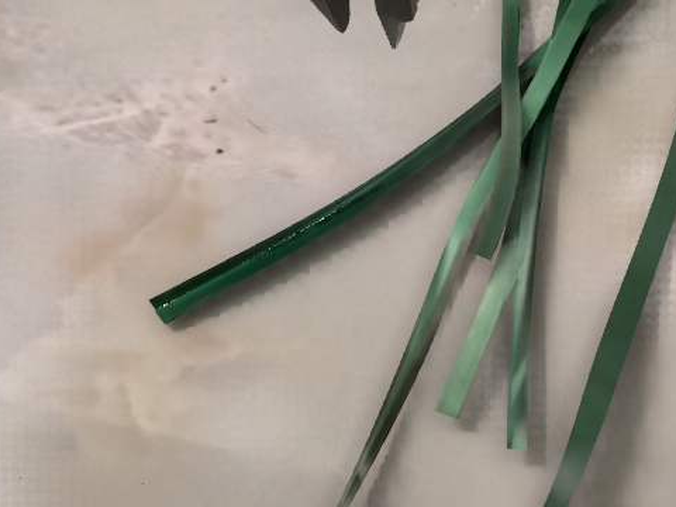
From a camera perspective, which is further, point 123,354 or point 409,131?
point 409,131

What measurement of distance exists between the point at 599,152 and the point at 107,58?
225mm

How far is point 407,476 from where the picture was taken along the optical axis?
0.47 meters

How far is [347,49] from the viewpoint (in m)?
0.60

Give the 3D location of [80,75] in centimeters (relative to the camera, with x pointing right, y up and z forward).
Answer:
(-11.6, 8.0, 59.4)

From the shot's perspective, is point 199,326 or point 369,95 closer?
point 199,326

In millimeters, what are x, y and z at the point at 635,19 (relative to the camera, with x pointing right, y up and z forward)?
(140, 110, 614)

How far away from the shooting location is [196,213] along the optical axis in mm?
546

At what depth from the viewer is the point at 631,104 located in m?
0.58

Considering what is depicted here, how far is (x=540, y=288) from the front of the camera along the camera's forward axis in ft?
1.71

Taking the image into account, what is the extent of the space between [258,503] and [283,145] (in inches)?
6.66

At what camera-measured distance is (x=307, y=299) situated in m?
0.52

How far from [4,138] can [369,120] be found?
0.520 feet

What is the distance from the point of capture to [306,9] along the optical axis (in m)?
0.62

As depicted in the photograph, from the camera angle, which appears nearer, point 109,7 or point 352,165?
point 352,165

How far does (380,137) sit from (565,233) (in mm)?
92

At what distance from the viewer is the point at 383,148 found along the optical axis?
0.57 metres
